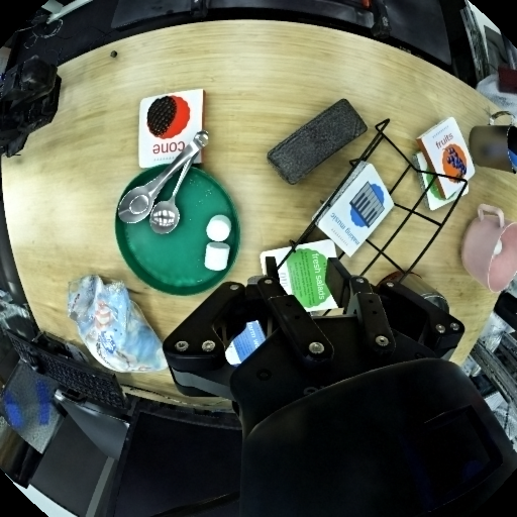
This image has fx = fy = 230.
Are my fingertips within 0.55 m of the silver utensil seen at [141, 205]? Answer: Yes.
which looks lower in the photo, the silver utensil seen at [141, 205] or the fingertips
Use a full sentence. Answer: In the photo, the fingertips appear lower than the silver utensil seen at [141, 205].
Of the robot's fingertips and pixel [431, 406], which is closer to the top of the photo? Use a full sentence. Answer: The robot's fingertips are nearer the top of the photo than pixel [431, 406].
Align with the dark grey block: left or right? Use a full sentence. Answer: With respect to the fingers, the dark grey block is located on the right.
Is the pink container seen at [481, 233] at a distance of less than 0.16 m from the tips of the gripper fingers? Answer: No.
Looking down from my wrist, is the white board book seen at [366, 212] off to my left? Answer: No.
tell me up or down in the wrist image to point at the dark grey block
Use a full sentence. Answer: In this camera frame, the fingers aim at the dark grey block once they move up.
